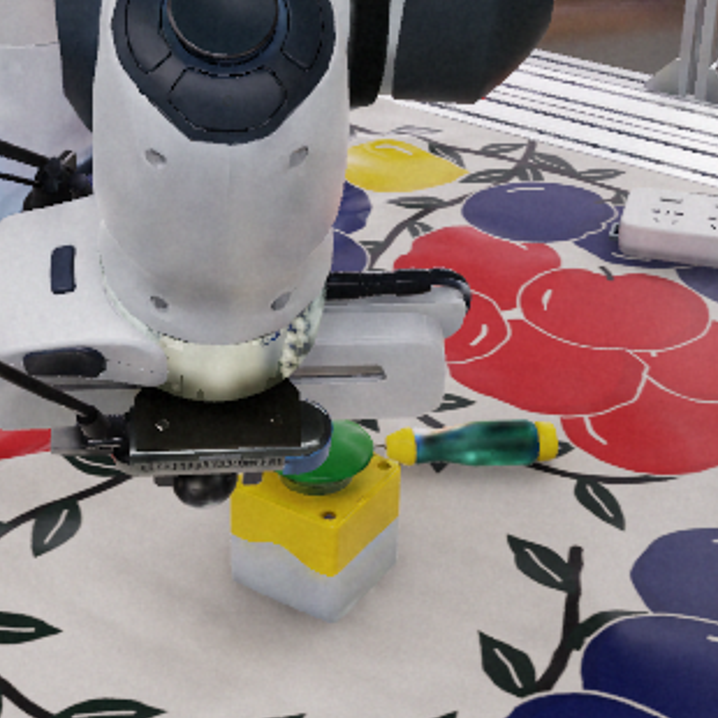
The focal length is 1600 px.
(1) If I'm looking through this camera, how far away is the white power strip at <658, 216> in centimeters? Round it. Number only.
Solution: 123
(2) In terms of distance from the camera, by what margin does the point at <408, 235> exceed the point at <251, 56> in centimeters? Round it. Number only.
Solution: 77
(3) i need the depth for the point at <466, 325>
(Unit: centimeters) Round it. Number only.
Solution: 114
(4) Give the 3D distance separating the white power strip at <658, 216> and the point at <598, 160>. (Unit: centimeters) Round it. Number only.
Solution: 17
